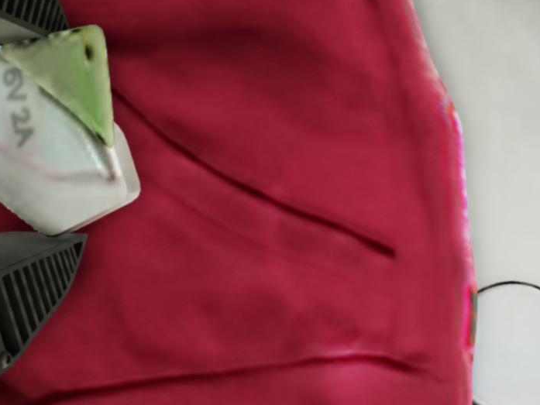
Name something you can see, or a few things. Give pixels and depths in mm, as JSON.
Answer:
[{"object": "white plug charger", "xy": [25, 120], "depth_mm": 172}]

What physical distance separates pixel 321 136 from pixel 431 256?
52 mm

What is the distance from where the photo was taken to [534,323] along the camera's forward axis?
23.3 cm

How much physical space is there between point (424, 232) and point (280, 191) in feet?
0.158

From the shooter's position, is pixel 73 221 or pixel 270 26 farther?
pixel 270 26

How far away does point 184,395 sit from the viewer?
8.10 inches

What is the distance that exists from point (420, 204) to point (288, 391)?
0.237ft

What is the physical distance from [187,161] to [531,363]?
0.149 m

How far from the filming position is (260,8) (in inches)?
7.90

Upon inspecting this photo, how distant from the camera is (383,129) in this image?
0.200 m

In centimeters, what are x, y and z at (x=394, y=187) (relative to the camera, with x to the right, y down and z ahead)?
(4.0, -0.5, 19.9)

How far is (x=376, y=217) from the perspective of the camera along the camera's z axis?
0.198m

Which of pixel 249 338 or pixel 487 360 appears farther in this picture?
pixel 487 360

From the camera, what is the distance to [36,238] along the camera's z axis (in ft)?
0.584

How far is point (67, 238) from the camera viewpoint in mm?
178

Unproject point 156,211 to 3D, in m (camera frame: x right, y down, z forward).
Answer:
(-0.036, 0.003, 0.204)

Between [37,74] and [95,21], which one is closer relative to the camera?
[37,74]

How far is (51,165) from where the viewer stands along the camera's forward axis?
0.568 feet
